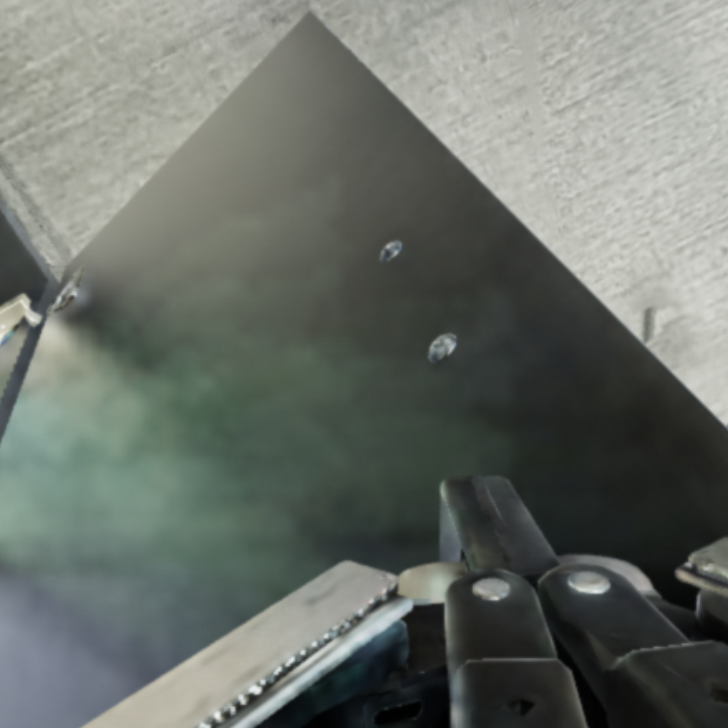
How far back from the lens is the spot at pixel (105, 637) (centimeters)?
29.3 centimeters.

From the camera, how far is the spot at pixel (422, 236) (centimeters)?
31.3 centimeters.

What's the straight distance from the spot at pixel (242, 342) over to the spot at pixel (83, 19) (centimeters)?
59.0 centimeters.

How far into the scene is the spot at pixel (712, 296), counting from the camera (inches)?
42.3 inches.

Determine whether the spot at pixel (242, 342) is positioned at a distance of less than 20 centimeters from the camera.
No.

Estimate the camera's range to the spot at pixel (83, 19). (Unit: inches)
33.0 inches.

